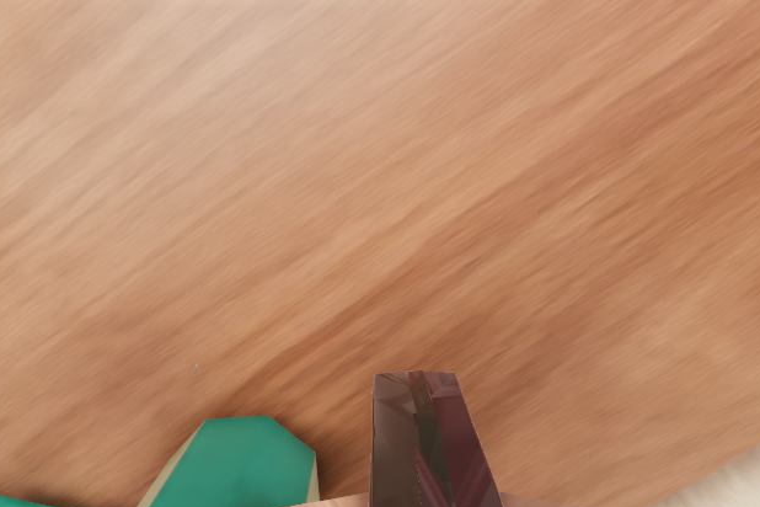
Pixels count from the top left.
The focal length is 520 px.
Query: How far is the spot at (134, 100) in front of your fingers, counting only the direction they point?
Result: 0.050 m
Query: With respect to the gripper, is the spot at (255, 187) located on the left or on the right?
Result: Left
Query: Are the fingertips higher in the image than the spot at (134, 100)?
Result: No
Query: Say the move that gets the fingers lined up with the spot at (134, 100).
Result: Left by 0.058 m, up by 0.052 m
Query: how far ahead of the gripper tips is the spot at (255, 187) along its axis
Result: 0.051 m
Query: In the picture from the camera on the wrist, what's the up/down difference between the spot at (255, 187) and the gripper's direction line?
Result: Up by 0.033 m
